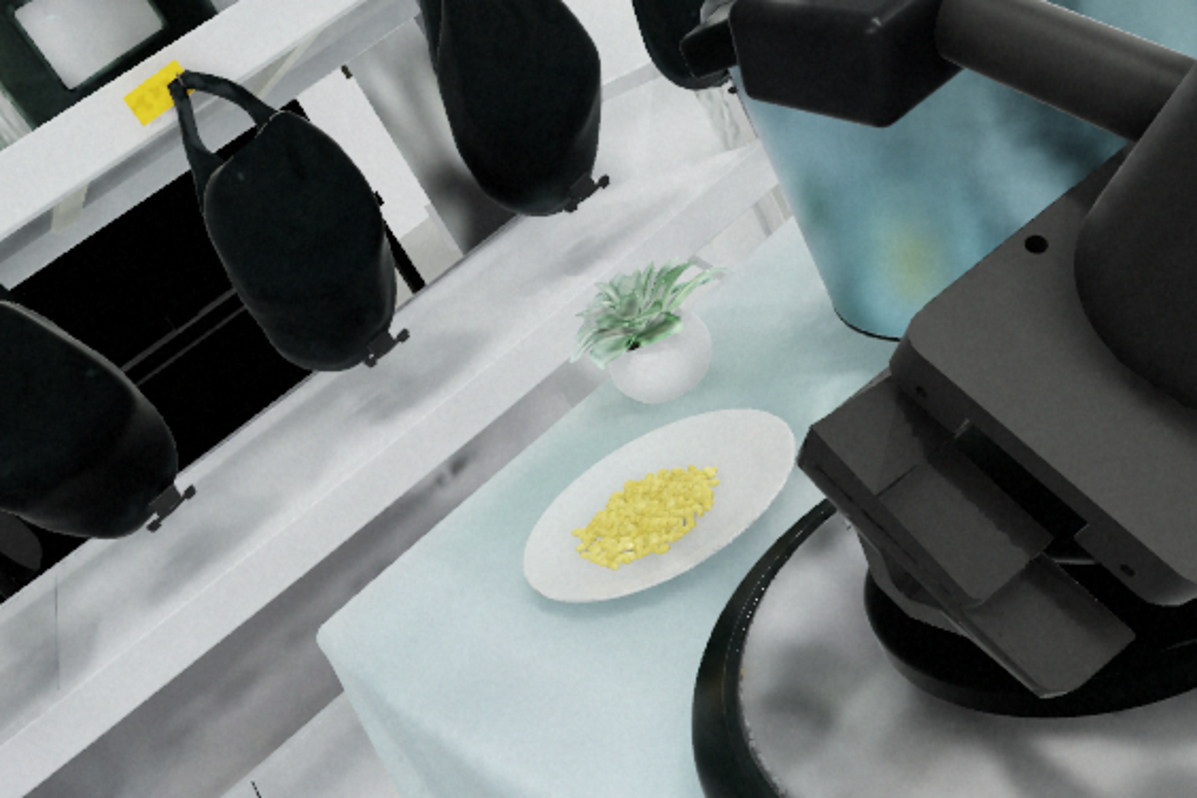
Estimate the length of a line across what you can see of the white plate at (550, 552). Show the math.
Real size ≈ 15.0 cm
Edges: (526, 579), (791, 432)
Size in pixels = √((791 - 526)² + (579 - 432)²) = 303 px
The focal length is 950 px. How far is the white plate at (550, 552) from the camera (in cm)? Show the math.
Distance = focal length × real size / size in pixels = 950 × 15.0 / 303 = 47.0 cm
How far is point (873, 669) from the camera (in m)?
0.273
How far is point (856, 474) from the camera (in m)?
0.182
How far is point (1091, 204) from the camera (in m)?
0.173
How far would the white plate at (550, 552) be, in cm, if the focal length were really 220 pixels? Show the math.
Distance = focal length × real size / size in pixels = 220 × 15.0 / 303 = 10.9 cm
